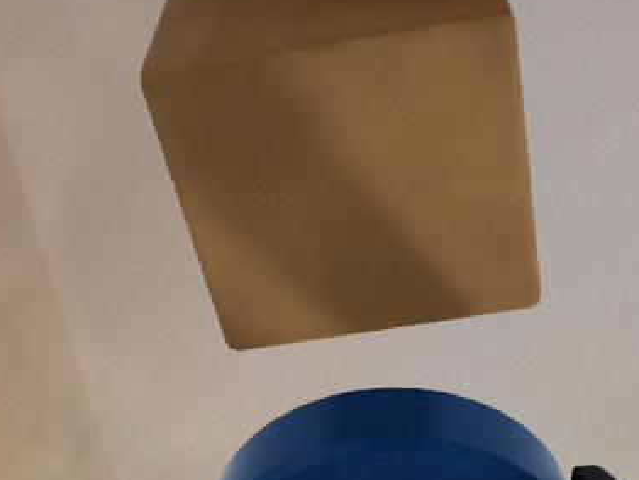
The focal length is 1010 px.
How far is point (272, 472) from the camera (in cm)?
9.9
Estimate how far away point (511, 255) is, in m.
0.089
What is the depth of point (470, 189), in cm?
8.5
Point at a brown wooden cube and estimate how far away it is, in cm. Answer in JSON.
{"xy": [275, 128], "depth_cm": 8.1}
